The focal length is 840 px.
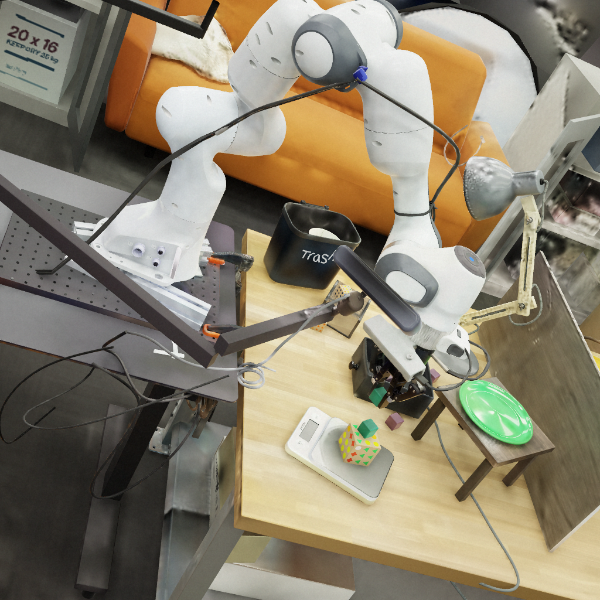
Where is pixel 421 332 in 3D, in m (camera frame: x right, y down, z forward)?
(0.211, 0.056, 1.454)

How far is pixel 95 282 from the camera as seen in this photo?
1656 millimetres

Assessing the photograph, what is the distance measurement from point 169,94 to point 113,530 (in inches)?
44.55

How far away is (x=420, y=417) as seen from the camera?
1.875 meters

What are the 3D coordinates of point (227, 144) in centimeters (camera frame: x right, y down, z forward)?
(-13.2, -28.1, 151.3)

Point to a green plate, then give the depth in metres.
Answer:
(516, 426), 1.735 metres

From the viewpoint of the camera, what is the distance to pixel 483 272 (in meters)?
1.406

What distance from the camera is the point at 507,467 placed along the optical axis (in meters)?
1.874

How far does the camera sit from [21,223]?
1.693 meters

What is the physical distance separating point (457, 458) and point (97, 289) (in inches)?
33.20

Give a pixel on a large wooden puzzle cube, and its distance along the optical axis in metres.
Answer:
(363,456), 1.613 metres

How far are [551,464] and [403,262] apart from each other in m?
0.687

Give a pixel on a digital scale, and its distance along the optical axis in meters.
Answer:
[324, 459], 1.601 meters

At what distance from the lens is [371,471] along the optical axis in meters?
1.631

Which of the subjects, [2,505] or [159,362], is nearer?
[159,362]

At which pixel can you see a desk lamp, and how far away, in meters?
(495, 187), 1.915 meters

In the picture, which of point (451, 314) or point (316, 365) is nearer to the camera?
point (451, 314)

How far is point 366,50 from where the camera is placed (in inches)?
49.20

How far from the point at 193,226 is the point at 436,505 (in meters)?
0.735

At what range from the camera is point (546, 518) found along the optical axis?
1756 millimetres

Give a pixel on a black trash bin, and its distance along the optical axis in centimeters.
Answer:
[313, 269], 202.0 centimeters

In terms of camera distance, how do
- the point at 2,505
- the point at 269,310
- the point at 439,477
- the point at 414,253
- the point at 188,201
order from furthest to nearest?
1. the point at 2,505
2. the point at 269,310
3. the point at 439,477
4. the point at 188,201
5. the point at 414,253
